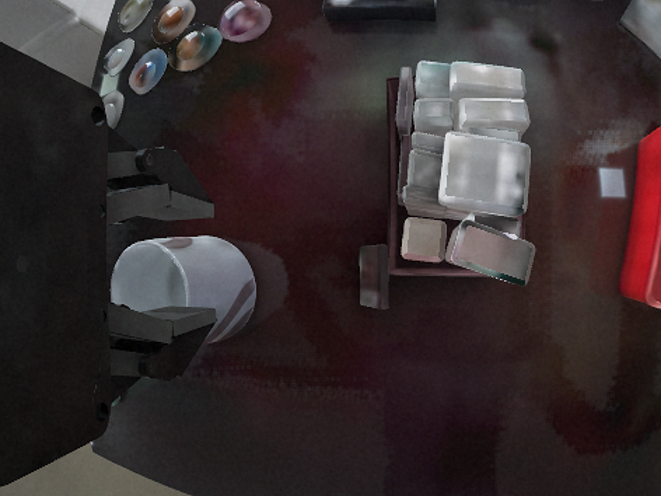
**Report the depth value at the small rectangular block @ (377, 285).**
The small rectangular block @ (377, 285) sits about 24.8cm away.

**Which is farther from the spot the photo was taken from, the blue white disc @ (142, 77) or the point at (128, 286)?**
The blue white disc @ (142, 77) is more distant.

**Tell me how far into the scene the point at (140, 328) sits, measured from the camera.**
Depth: 10.2cm.

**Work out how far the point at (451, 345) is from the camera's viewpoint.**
Around 26.9cm.

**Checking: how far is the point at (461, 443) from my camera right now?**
26.3cm, roughly.

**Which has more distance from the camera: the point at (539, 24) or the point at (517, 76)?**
The point at (539, 24) sits farther back.

